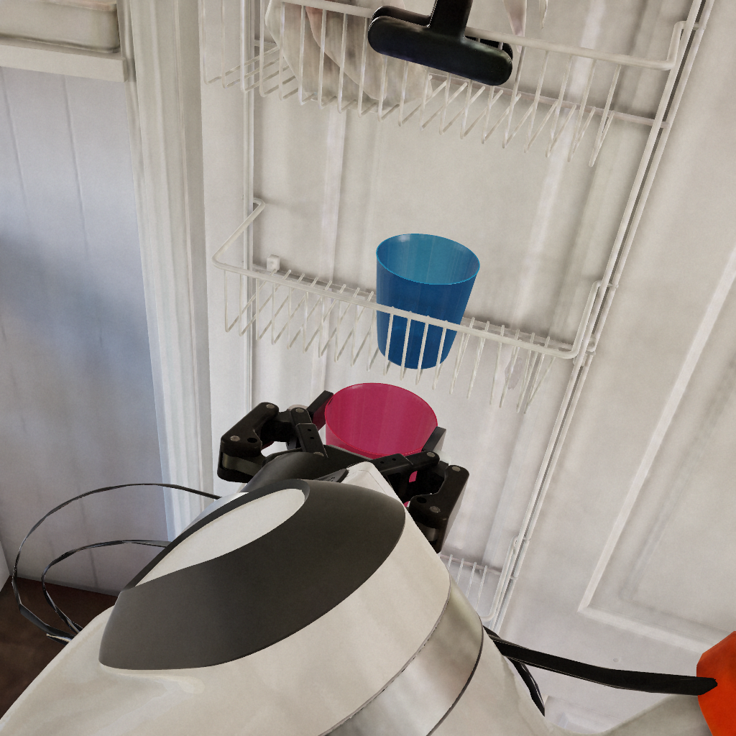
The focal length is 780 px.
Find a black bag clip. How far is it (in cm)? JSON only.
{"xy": [412, 34], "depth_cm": 43.2}
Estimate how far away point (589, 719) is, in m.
0.969
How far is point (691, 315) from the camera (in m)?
0.619
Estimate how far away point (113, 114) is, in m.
1.032
